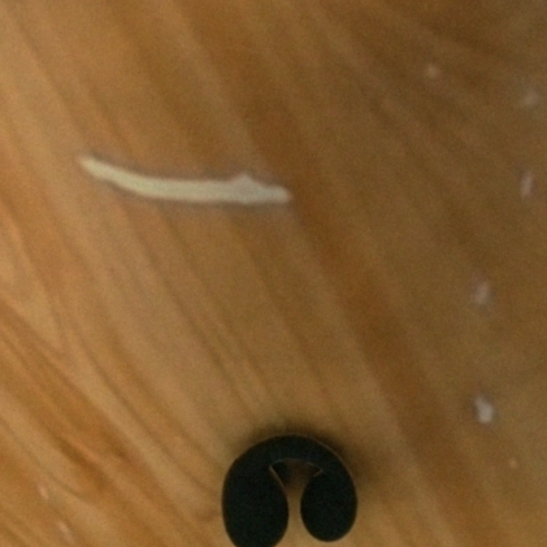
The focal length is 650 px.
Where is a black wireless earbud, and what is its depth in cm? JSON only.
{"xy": [248, 515], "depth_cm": 12.1}
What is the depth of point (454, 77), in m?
0.100
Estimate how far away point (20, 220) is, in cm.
11.0
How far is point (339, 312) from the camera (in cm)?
11.8
